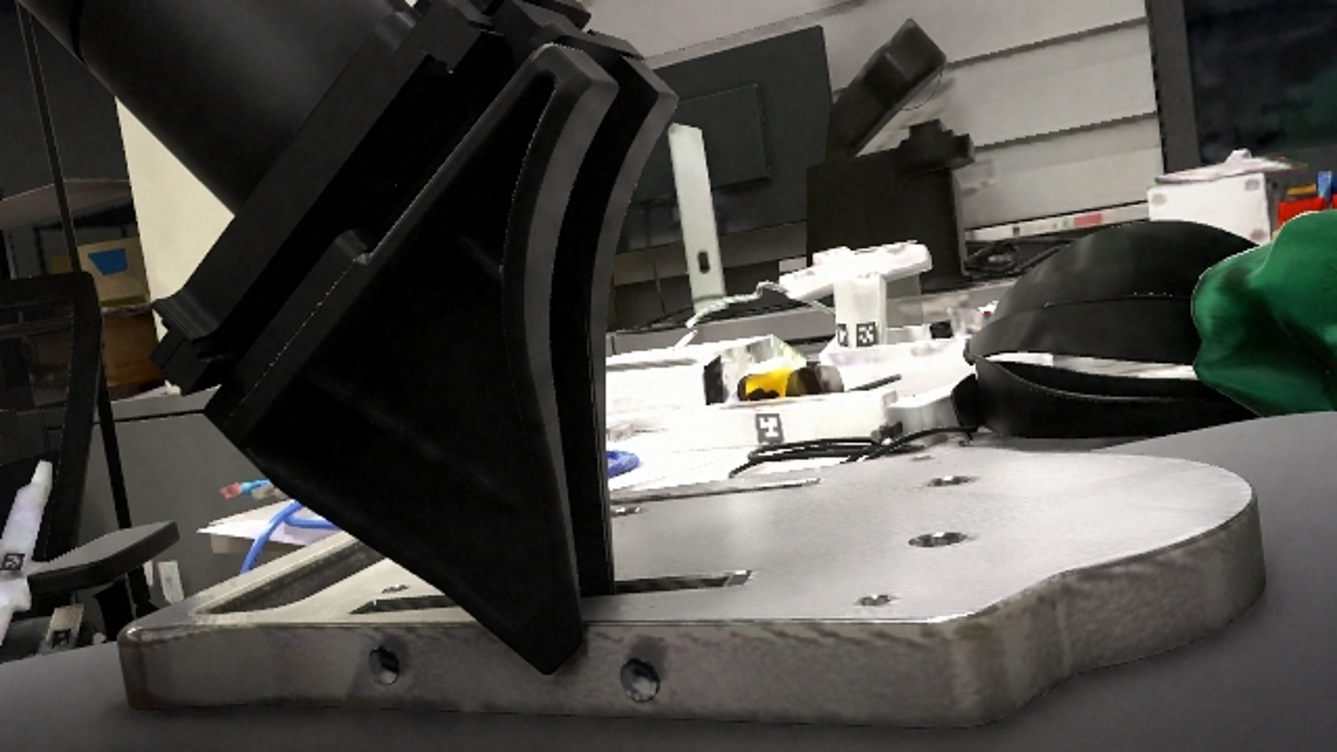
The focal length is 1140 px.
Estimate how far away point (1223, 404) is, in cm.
56.7
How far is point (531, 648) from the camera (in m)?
0.236
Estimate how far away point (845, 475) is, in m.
0.364
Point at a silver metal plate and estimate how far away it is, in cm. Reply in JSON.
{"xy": [863, 642], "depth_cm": 21.0}
